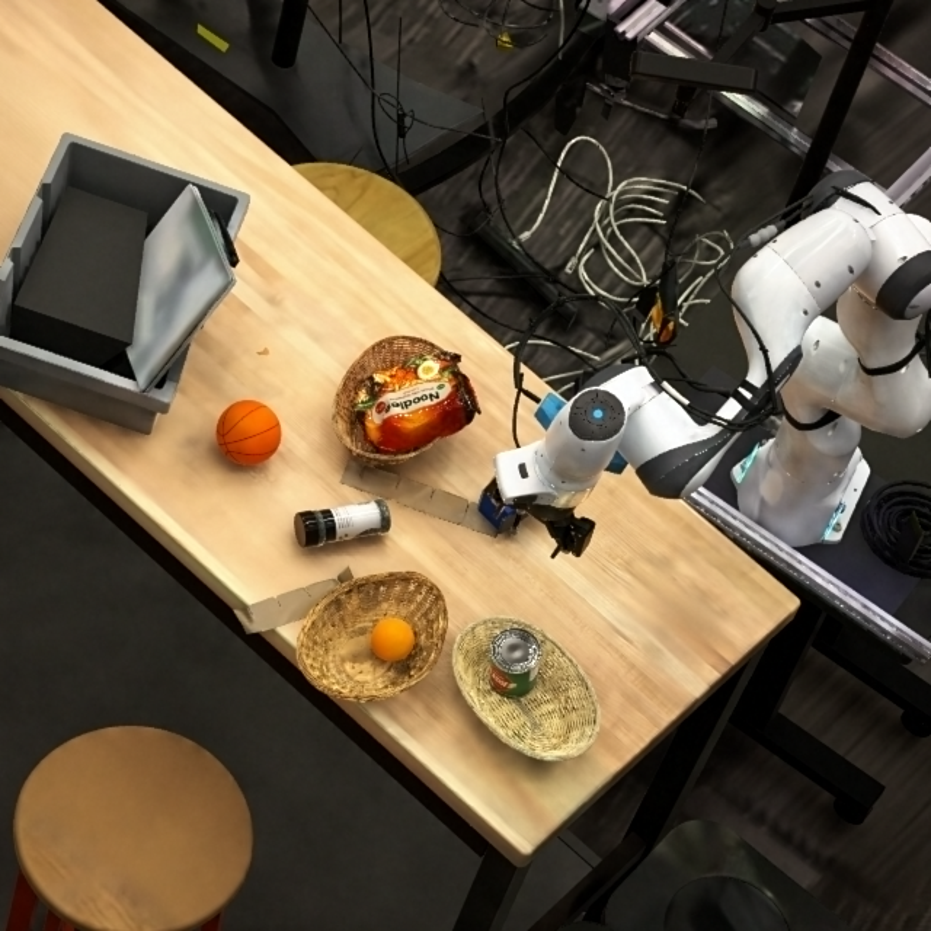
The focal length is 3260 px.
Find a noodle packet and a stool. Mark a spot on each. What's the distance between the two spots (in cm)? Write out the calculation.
Noodle packet: at (413, 400), depth ≈ 449.1 cm
Stool: at (105, 816), depth ≈ 448.1 cm
Gap across the image ≈ 71.3 cm
Depth gap = 449.1 - 448.1 = 1.0 cm
Total distance = sqrt(gap across the image^2 + depth gap^2) = sqrt(71.3^2 + 1.0^2) = 71.3 cm
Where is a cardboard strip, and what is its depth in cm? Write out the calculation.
Location: (422, 495)
Edge pixels: (344, 470), (488, 521)
Apparent span = sqrt((488 - 344)^2 + (521 - 470)^2) = 153 px
Actual span ≈ 21.0 cm
Distance = focal length * actual span / apparent span = 3260 * 21.0 / 153 = 447.5 cm
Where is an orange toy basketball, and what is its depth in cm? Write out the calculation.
Location: (258, 426)
Edge pixels: (219, 418), (277, 447)
Apparent span = sqrt((277 - 219)^2 + (447 - 418)^2) = 65 px
Actual span ≈ 8.8 cm
Distance = focal length * actual span / apparent span = 3260 * 8.8 / 65 = 441.4 cm
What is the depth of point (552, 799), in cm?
426.3
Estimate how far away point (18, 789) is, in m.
5.255
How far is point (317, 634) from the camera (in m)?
4.304
